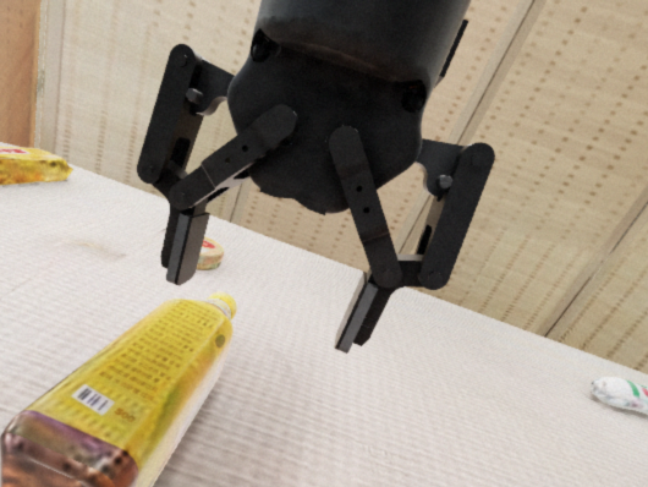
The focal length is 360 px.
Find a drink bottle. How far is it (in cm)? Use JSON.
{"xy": [72, 465], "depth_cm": 13.6}
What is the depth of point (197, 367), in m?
0.204
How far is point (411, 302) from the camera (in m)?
0.617
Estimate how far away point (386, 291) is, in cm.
16.4
